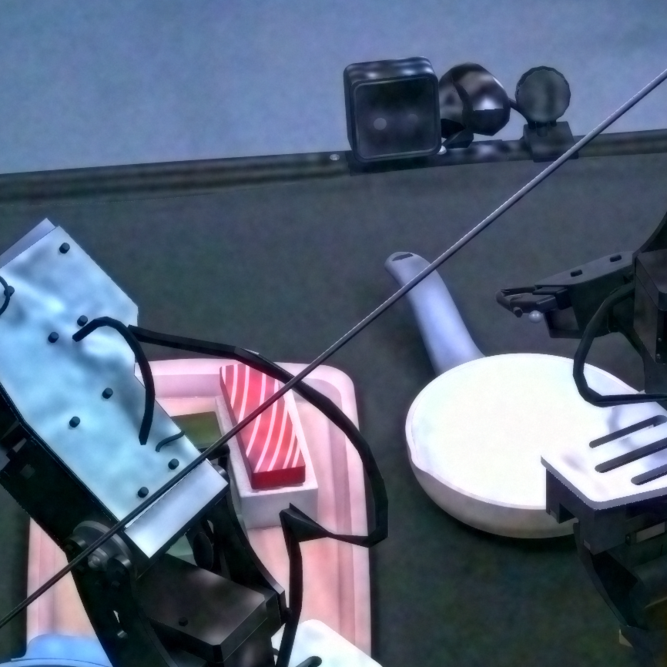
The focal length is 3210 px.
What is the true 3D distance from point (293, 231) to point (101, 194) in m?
0.11 m

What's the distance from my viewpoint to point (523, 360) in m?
1.53 m

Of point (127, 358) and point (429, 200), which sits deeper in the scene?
point (429, 200)

